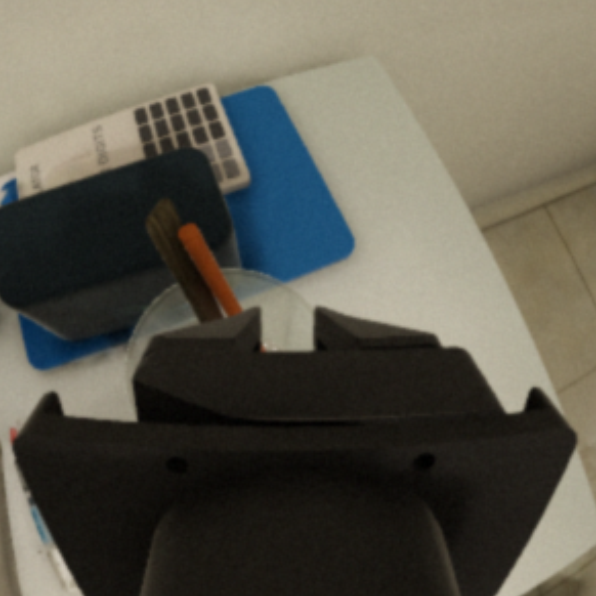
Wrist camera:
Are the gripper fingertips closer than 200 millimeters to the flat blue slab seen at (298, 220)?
yes

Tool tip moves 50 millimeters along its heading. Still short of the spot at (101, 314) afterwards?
yes

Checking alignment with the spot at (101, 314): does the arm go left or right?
left

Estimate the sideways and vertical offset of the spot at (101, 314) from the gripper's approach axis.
left: 109 millimeters / down: 44 millimeters

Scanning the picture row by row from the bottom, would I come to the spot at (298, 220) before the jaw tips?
no

